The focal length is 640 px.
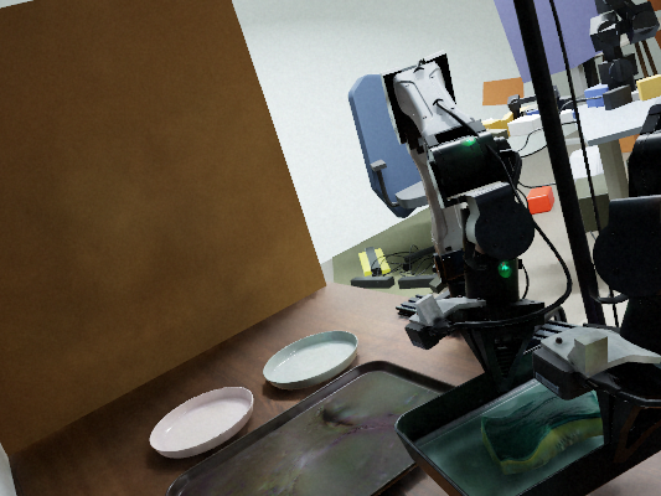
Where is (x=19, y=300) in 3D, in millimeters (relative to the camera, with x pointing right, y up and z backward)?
(-605, -103, -1239)

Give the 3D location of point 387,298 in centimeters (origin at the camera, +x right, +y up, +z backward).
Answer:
(12.4, -11.0, -138.7)

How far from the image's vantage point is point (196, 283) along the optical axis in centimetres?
142.5

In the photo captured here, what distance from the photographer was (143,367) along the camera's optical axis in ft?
4.530

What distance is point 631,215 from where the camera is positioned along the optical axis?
0.434 m

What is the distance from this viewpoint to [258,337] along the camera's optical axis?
1419 millimetres

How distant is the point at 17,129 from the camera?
121.1cm

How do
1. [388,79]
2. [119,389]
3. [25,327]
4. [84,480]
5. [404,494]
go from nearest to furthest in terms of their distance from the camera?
1. [404,494]
2. [388,79]
3. [84,480]
4. [25,327]
5. [119,389]

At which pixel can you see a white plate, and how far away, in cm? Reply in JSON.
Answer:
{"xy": [197, 424], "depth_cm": 110.6}

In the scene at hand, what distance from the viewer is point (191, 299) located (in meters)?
1.422

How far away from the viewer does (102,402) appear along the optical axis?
1.342 meters

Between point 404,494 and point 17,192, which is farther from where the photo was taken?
point 17,192

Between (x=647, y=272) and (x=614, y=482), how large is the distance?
0.347 meters

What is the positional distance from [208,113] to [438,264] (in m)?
0.654

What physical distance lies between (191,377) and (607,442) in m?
0.961

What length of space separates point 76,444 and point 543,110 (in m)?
1.010

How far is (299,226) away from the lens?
1.549 metres
